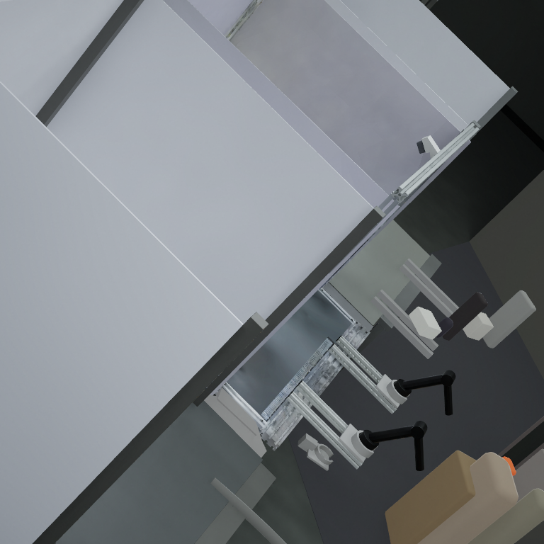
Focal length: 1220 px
How far does the camera sit from the spot at pixel (154, 422)? A rough figure will do.
Answer:
9 ft.
How far does the camera sit from the spot at pixel (179, 504)? A rough figure will do.
Answer:
12 ft.
How far does the camera sit from the spot at pixel (367, 452)? A rough figure will do.
Answer:
15 ft.
How far does the camera sit from the spot at pixel (445, 378)? A rough figure will do.
Answer:
16 ft.
How far does the camera sit from the spot at pixel (228, 451)? A rough figure will do.
Answer:
13 ft.
How far does the camera sit from the spot at pixel (394, 272)? A rough figure will do.
Answer:
20 ft.
Determine the distance from the spot at pixel (228, 451) to the spot at pixel (394, 272). A rough figure will do.
Answer:
7 ft.
Work out how far the spot at pixel (173, 506) is from the camera's viewpoint. A rough figure will do.
Answer:
12 ft.
